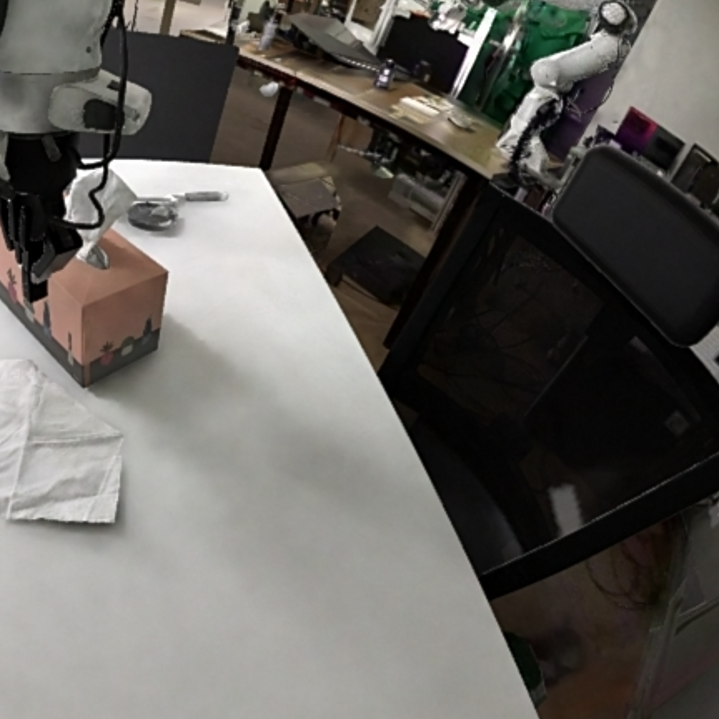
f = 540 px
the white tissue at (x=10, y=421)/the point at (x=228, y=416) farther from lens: point at (x=228, y=416)
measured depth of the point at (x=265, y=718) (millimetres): 377
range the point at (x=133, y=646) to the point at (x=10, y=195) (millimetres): 364
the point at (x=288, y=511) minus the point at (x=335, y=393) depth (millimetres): -157
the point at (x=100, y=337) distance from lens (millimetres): 534
